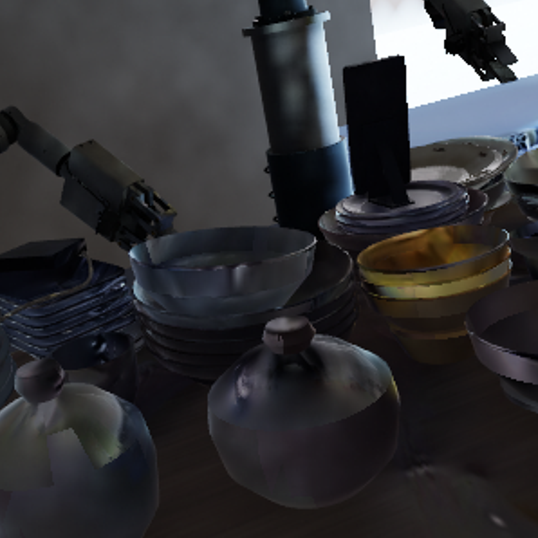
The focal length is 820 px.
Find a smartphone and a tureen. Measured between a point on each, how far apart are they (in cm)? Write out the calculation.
Smartphone: pixel (365, 98), depth: about 94.7 cm
Tureen: pixel (336, 437), depth: about 55.0 cm
Gap across the image: about 33.0 cm
Depth gap = 94.7 - 55.0 = 39.7 cm
Total distance = sqrt(gap across the image^2 + depth gap^2) = sqrt(33.0^2 + 39.7^2) = 51.6 cm
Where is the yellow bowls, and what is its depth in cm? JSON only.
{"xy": [417, 296], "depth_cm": 71.9}
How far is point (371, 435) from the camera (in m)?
0.559
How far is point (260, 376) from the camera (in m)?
0.583
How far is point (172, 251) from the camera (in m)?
0.836
